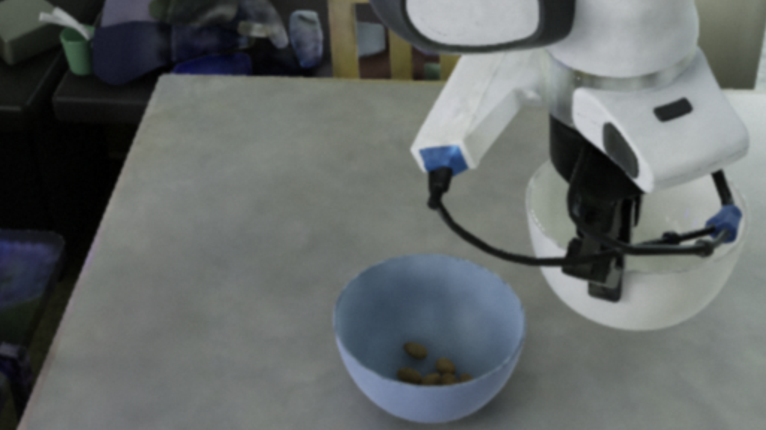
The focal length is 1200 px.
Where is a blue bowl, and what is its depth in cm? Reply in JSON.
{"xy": [487, 330], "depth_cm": 98.4}
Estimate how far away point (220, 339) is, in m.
1.025
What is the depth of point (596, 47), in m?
0.638
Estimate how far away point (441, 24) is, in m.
0.630
